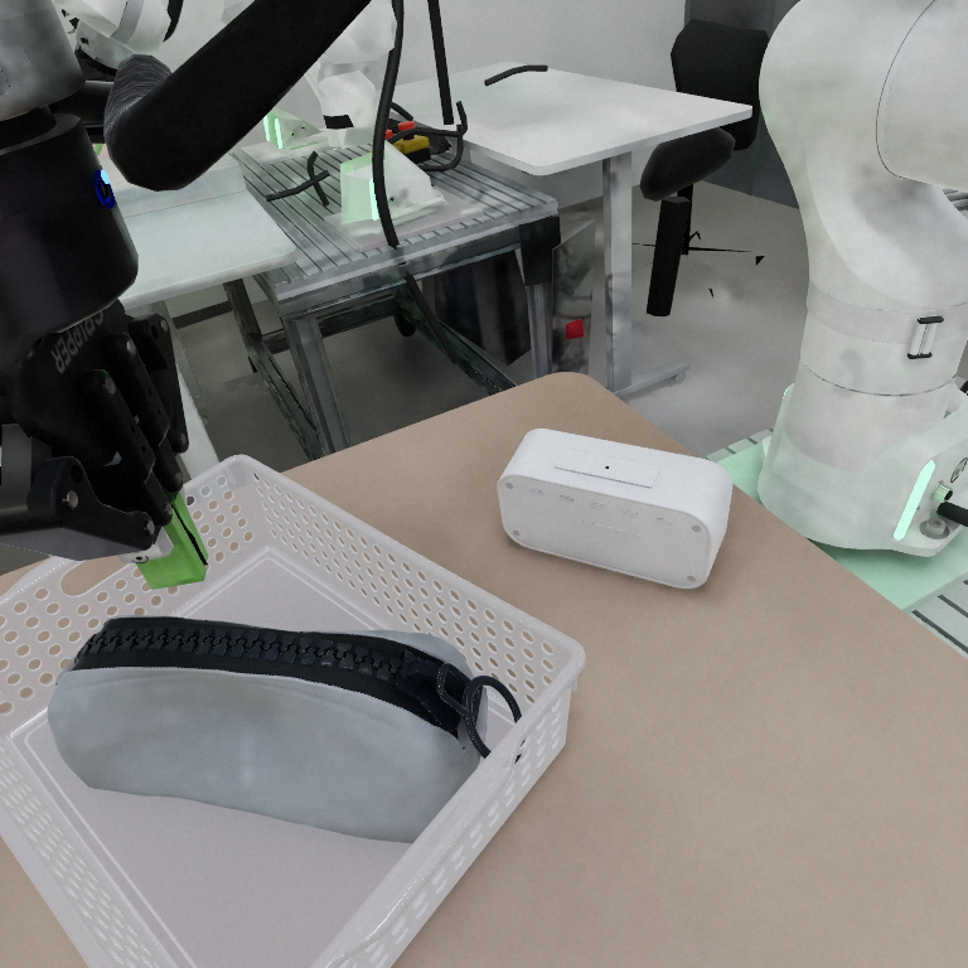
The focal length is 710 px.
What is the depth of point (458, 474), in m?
0.560
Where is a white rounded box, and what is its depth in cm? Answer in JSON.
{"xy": [629, 512], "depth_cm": 41.8}
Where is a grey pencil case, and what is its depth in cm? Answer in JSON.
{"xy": [279, 755], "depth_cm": 34.5}
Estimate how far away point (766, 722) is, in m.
0.369
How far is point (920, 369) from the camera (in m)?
0.508
